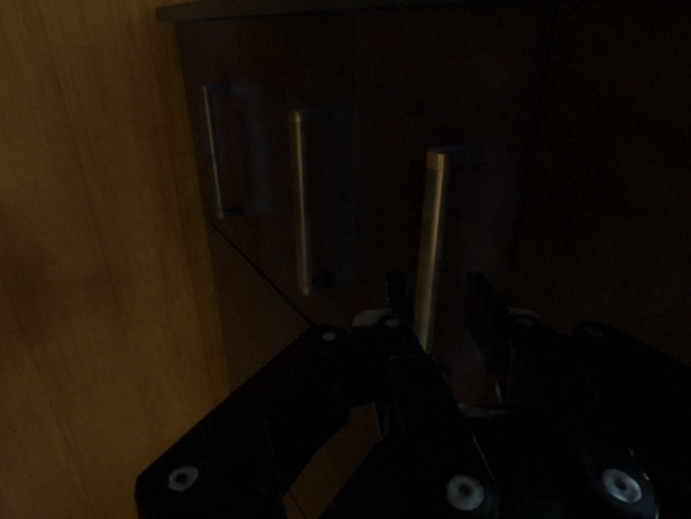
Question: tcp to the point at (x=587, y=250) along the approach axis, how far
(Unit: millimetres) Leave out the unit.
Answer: 20

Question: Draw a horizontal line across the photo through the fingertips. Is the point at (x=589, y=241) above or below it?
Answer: above

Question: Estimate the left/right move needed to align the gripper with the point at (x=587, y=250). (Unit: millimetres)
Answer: right: 77

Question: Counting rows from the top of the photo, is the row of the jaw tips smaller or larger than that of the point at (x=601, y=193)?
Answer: larger

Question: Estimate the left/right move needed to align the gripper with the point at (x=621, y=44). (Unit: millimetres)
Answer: right: 75

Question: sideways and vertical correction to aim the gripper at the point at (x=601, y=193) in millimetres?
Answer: right: 77; up: 38

